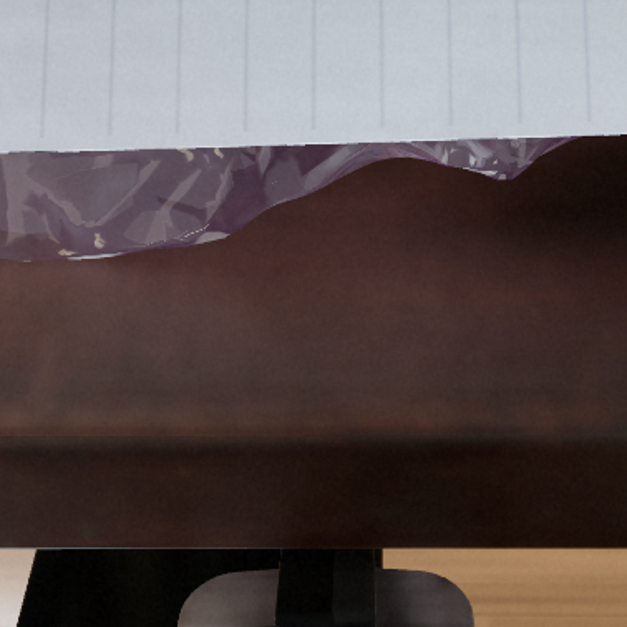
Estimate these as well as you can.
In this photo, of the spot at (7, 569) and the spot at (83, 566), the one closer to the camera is the spot at (83, 566).
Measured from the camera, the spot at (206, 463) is 115 mm away.
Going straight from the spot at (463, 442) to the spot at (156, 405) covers 33 mm.
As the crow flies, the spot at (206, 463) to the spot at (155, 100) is 39 mm.
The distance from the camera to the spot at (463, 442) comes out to 111 mm.
